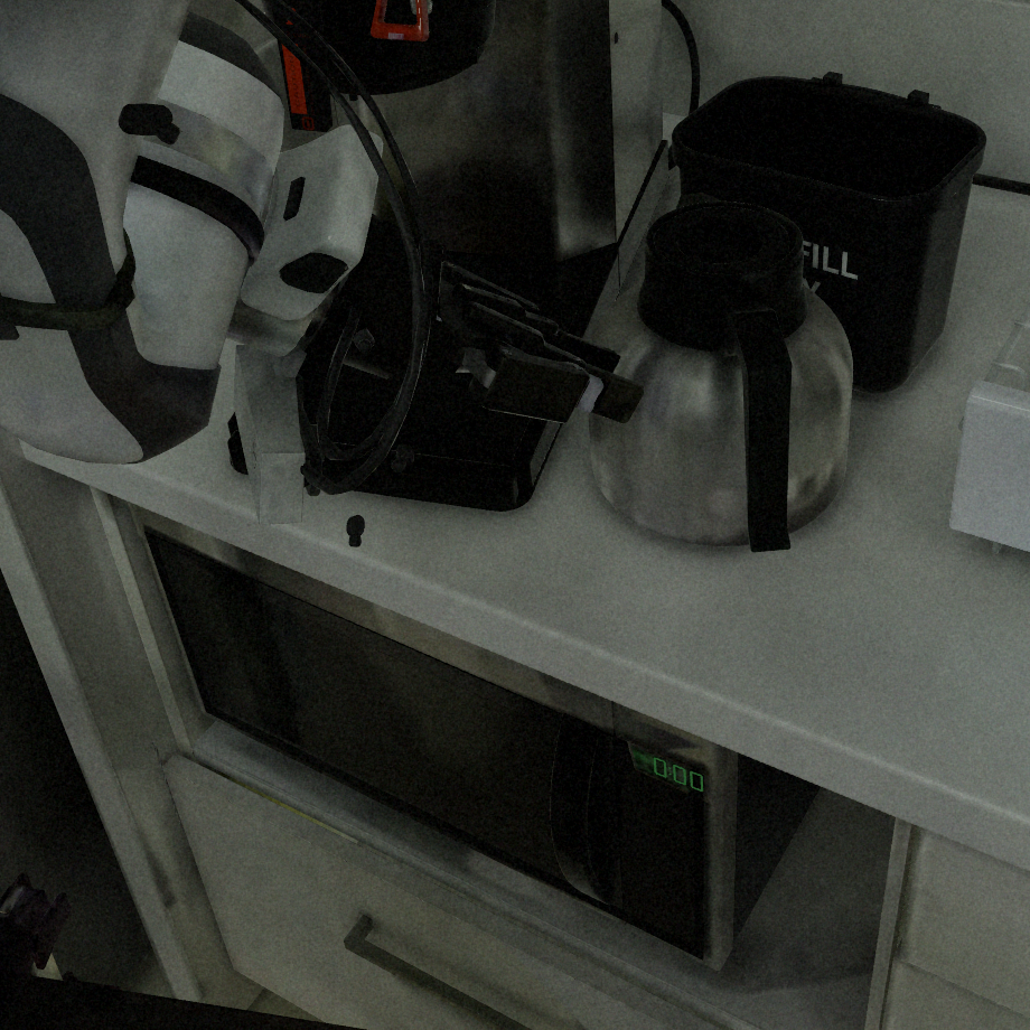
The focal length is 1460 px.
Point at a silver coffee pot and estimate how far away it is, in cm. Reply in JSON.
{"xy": [729, 314], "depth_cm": 80.8}
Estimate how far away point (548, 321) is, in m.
0.78
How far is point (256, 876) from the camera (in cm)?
136.5
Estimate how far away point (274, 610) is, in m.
1.12
